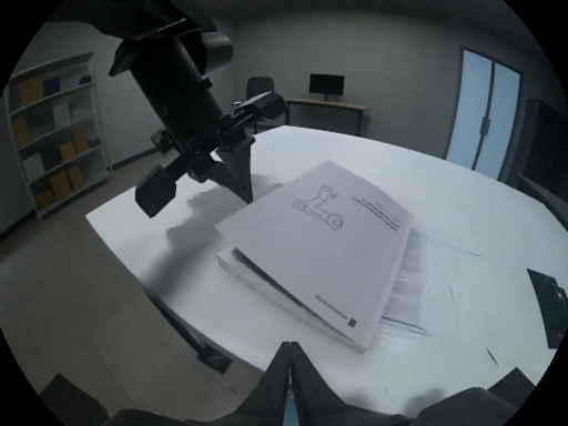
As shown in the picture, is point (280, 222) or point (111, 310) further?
point (111, 310)

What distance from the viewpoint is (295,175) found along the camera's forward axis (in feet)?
1.270

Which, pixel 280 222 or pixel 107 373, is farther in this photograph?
pixel 107 373

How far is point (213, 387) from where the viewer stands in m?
0.589

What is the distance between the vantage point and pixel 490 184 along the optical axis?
45.3 cm

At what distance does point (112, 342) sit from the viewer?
2.110 ft

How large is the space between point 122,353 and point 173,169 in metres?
1.035

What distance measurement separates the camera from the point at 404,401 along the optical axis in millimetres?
88

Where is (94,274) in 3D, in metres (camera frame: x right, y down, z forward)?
(-1.253, 0.408, 0.956)

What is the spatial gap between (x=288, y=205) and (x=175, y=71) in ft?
0.551

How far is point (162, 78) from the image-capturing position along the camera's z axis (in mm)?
133

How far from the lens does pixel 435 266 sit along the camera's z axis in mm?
195

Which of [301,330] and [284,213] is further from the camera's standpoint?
[284,213]

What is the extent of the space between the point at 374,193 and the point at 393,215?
0.040 meters

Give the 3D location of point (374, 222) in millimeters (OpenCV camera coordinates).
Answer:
(102, 11, 224)

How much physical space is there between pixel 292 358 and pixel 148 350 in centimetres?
100.7

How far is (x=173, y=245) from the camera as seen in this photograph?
21.9cm

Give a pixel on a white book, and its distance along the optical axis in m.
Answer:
(326, 237), 0.189 m
